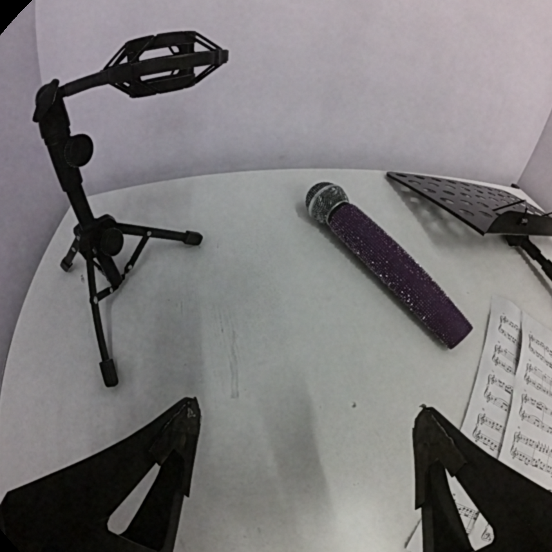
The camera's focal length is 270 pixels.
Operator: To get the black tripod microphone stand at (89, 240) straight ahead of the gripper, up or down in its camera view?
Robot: Up
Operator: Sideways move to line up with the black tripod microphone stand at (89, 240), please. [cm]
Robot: Left: 16.8 cm
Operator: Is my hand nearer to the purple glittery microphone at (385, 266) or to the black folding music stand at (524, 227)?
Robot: The purple glittery microphone
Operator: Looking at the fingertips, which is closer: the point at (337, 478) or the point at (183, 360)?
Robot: The point at (337, 478)
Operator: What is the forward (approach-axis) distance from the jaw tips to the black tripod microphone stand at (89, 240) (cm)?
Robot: Approx. 8.8 cm
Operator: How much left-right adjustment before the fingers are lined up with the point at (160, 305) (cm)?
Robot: Left: 13.9 cm
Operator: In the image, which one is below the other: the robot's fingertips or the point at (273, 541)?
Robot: The point at (273, 541)
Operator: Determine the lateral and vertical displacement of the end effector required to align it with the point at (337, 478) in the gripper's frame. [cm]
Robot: Right: 2.1 cm / down: 9.9 cm
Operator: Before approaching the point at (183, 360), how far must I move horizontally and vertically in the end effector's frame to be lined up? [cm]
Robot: Left: 10.1 cm / down: 5.2 cm
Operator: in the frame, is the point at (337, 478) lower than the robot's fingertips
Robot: Yes
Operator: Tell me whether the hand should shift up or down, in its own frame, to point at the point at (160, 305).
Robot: Down
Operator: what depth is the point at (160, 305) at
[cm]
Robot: Approx. 22.4 cm
